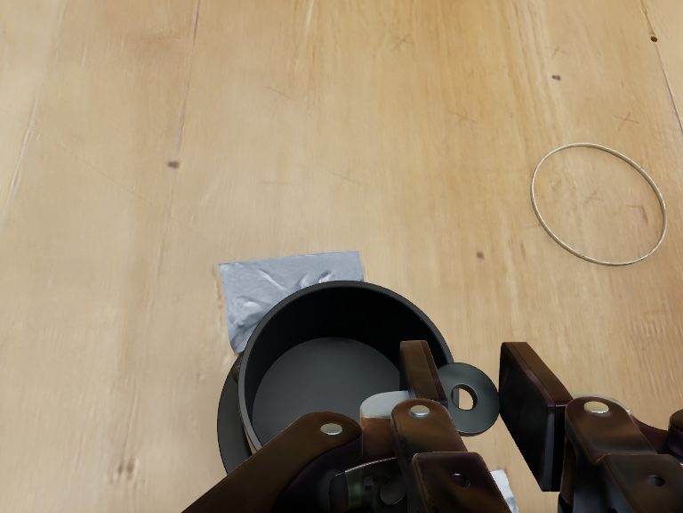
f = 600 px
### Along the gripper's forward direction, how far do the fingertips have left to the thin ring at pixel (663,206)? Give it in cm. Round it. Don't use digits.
Nineteen centimetres.

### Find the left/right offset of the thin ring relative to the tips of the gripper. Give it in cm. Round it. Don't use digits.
Fifteen centimetres right.

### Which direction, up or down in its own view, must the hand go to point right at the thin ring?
Up.

